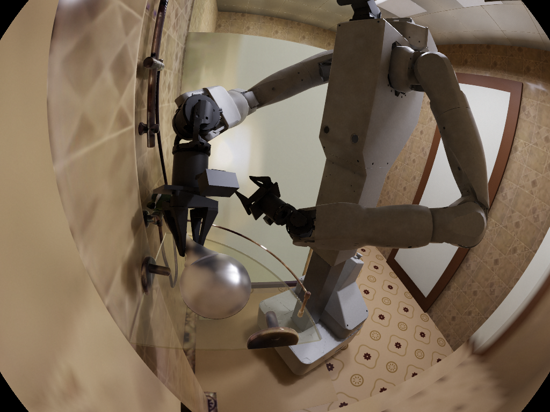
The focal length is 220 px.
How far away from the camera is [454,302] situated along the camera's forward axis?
125.4cm

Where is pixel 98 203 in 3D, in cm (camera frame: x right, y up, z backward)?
(-17.7, 0.3, -17.3)

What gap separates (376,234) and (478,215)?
0.26 m

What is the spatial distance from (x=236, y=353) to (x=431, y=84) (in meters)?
1.58

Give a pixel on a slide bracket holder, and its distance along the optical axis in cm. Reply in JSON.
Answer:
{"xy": [147, 61], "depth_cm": 44.5}

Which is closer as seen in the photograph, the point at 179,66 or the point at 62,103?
the point at 62,103

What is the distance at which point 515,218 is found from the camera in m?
0.82

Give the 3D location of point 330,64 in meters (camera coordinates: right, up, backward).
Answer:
(0.214, 0.546, -0.712)

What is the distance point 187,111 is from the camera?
0.29 meters

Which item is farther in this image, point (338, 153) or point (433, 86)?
point (338, 153)

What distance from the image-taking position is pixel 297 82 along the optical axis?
2.318 feet

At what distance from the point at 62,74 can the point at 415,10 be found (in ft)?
6.32

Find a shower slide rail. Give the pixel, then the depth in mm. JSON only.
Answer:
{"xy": [146, 127], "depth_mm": 560}

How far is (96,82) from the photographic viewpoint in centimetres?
13.5

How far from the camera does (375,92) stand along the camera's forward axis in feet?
1.68

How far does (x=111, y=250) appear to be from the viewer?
0.660 feet

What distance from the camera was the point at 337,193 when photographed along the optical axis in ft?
2.51

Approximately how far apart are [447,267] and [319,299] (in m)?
1.25

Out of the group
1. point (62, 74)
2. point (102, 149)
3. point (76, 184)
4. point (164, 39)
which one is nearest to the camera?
point (62, 74)
